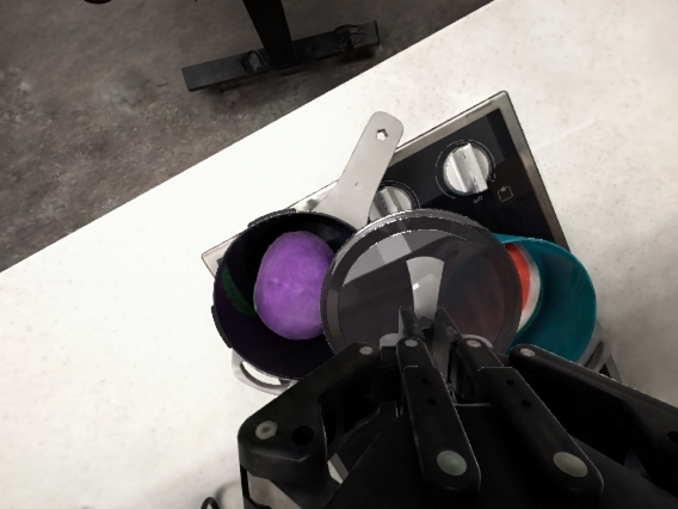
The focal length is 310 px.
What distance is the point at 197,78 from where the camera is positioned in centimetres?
100.3

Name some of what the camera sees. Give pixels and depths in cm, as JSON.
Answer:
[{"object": "hob knob", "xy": [475, 169], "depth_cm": 25.0}]

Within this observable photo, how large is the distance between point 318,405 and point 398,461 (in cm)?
2.6

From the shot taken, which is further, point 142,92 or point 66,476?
point 142,92

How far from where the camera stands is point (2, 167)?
1.125 metres

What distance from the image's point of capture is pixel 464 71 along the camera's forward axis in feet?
0.862

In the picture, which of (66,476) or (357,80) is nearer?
(357,80)

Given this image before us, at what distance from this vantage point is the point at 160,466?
0.318 m

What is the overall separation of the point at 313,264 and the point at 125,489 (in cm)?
31.5

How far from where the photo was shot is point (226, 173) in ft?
0.903

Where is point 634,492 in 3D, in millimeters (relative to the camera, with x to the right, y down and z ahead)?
(64, 52, 64)

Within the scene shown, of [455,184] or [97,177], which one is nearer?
[455,184]

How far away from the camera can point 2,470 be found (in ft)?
1.040

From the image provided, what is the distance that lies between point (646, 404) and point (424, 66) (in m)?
0.269

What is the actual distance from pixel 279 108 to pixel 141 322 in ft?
3.215

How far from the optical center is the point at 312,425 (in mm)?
82

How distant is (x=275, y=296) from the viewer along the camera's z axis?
0.739 feet

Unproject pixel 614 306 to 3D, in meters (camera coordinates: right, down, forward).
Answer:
(0.274, 0.052, 0.296)
